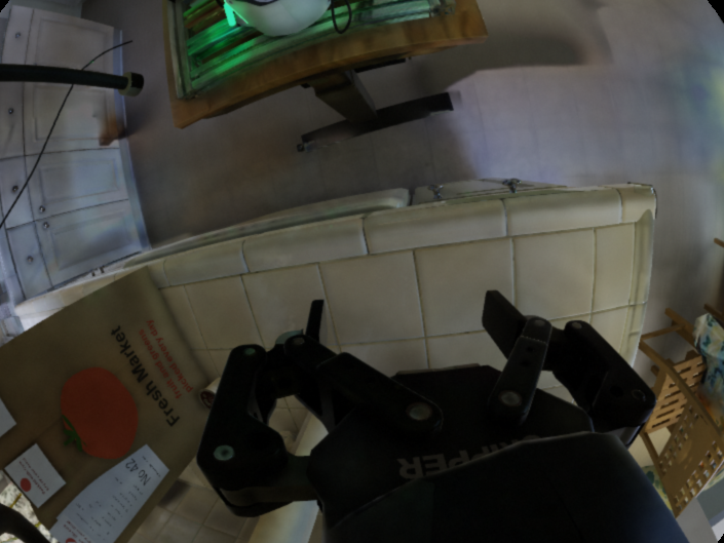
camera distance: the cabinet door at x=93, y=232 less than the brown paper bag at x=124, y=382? No
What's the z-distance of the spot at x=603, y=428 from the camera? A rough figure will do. Approx. 7 centimetres
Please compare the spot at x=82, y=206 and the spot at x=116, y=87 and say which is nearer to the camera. The spot at x=116, y=87
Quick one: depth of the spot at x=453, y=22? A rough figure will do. Approx. 36 centimetres
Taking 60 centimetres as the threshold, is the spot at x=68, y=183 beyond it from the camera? Yes
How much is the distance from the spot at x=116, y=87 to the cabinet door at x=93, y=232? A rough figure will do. Approx. 108 centimetres
